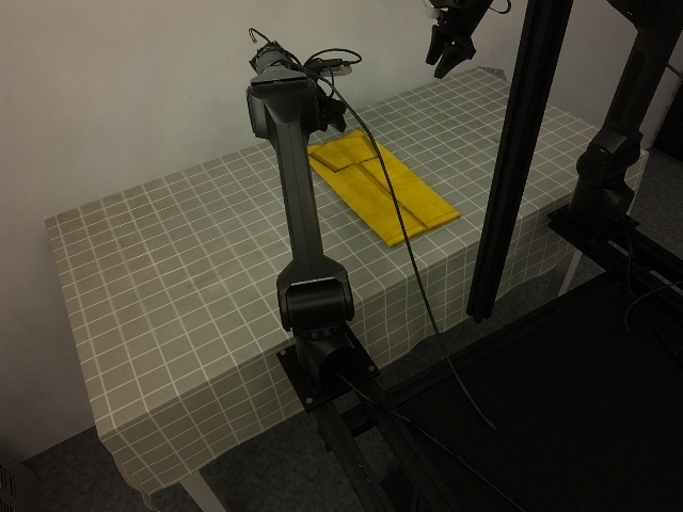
closest between the spot at pixel <161, 3> and the wires near <447, 450>: the wires near <447, 450>
the spot at pixel <104, 252> depth estimate: 0.97 meters
distance the spot at pixel <158, 28> to the wires near <447, 450>: 0.91 meters
depth of the spot at pixel <158, 28>: 0.94 meters
closer to viewer the spot at pixel <483, 122> vs the spot at pixel <469, 323>: the spot at pixel <483, 122>
